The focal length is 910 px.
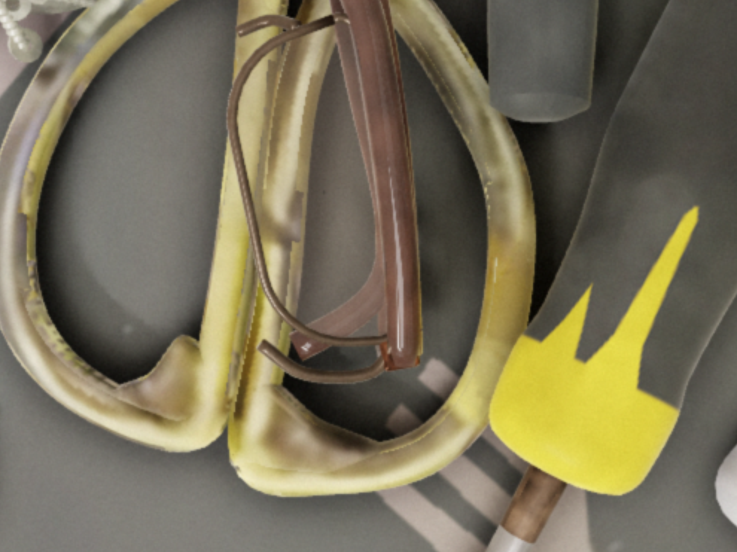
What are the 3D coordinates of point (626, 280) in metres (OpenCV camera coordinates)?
(0.043, 0.001, 0.149)

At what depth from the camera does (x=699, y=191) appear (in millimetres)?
146

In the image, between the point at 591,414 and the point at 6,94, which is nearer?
the point at 591,414

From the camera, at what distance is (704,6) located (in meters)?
0.151

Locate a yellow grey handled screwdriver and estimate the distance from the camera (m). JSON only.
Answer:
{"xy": [703, 104], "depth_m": 0.146}

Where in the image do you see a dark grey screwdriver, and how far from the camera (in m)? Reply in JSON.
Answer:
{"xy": [550, 14], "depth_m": 0.163}

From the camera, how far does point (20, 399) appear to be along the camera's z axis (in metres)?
0.190

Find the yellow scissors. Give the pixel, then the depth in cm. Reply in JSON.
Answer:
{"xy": [179, 399], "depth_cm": 17.6}

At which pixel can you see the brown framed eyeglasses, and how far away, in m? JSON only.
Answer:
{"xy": [341, 72], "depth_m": 0.155}

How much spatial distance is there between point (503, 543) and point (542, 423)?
2.6cm

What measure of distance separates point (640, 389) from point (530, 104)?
0.055 m

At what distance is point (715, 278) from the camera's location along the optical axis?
0.149m

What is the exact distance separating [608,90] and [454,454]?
7.9cm

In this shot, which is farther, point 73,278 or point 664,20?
point 73,278

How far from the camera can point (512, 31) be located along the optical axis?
16.5 centimetres

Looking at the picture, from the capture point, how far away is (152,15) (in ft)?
0.607

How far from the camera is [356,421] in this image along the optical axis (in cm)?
18.3

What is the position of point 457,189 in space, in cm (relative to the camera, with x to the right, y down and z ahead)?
(1.8, -1.7, 18.3)

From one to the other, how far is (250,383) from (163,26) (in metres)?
0.076

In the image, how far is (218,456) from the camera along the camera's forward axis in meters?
0.185

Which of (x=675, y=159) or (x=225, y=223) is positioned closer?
(x=675, y=159)
